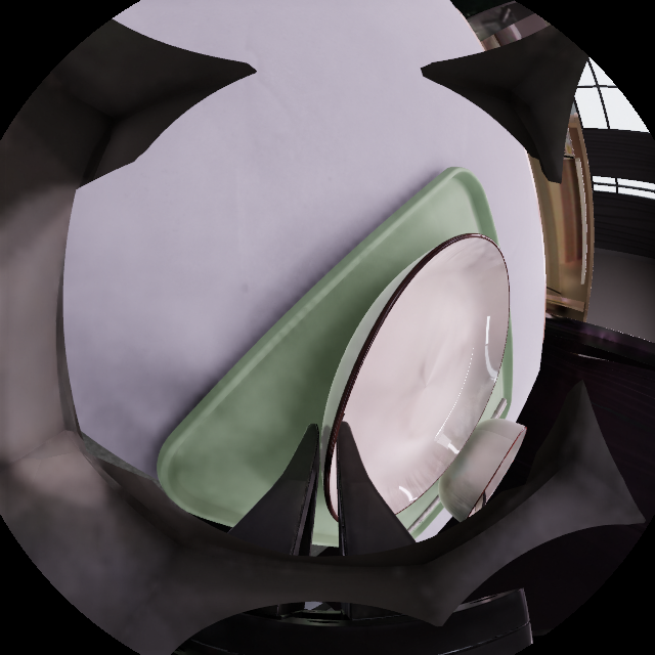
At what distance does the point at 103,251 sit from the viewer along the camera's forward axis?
6.1cm

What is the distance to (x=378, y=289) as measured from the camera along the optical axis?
12.5cm

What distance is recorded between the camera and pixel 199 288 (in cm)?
8.3

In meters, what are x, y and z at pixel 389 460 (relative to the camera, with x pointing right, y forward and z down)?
(0.041, 0.155, 0.088)

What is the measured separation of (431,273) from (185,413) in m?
0.130

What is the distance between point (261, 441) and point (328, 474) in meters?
0.041

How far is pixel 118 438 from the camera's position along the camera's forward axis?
0.243ft

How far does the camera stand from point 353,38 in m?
0.080

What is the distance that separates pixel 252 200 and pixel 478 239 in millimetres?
101

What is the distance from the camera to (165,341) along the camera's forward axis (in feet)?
0.264

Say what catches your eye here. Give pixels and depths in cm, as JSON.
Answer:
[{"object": "cream plate", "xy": [395, 388], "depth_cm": 13.2}]

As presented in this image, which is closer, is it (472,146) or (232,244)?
(232,244)

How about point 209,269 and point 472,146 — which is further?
point 472,146

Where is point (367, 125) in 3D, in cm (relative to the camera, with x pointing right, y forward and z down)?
(2.0, 10.2, -10.1)

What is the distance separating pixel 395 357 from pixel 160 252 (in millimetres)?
112

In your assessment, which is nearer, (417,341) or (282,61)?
(282,61)

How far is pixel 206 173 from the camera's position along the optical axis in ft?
0.241

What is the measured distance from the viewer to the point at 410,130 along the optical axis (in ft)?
0.383
